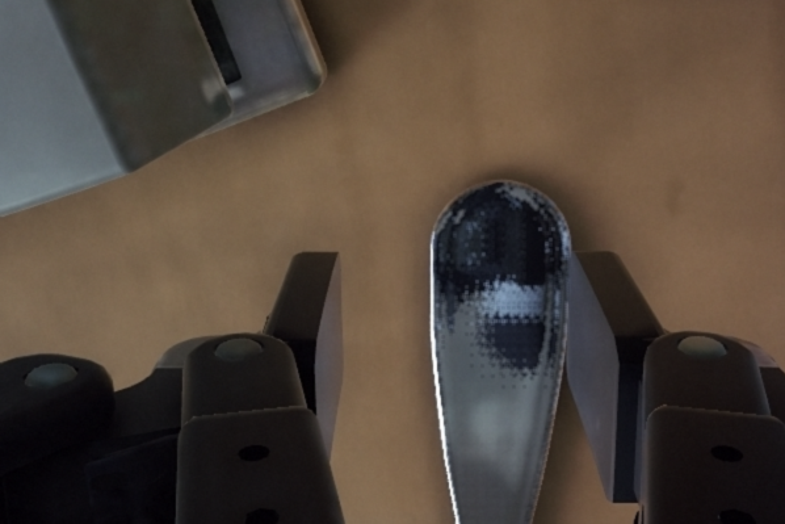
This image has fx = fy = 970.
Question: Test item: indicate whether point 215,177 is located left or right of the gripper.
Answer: left

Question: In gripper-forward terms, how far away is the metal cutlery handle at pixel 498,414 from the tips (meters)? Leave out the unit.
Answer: 0.025

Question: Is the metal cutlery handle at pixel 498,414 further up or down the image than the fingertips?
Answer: Down

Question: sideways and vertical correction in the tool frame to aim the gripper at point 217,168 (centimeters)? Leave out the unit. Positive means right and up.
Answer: (-4.3, 1.5)

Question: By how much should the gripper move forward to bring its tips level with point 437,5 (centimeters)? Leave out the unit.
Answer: 3.2

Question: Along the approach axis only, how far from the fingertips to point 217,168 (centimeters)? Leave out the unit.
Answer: 3.2

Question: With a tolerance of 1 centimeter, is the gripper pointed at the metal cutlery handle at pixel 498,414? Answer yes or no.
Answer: No

